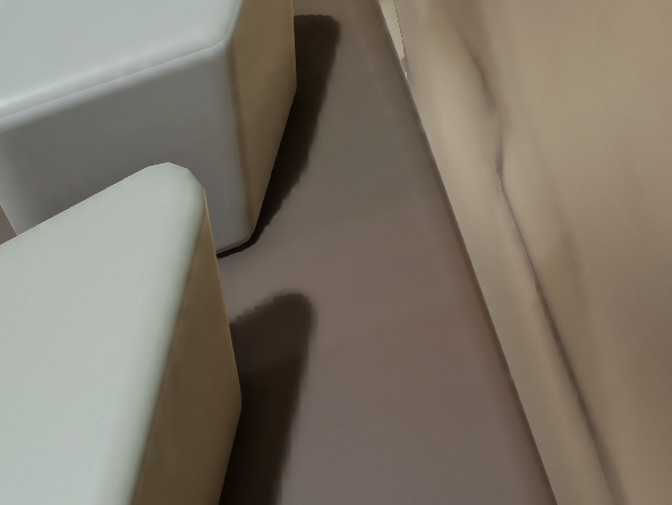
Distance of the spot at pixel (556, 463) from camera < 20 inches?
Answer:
yes
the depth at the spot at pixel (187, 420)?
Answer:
7 inches from the camera.
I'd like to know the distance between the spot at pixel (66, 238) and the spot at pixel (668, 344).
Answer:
Straight line: 5 inches.
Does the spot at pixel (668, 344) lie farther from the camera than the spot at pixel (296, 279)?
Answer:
no
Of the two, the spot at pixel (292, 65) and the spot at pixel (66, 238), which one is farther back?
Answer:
The spot at pixel (292, 65) is the farther one.
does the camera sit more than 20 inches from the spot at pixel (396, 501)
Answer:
no
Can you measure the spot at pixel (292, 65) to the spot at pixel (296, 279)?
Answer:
About 2 inches, straight-line.
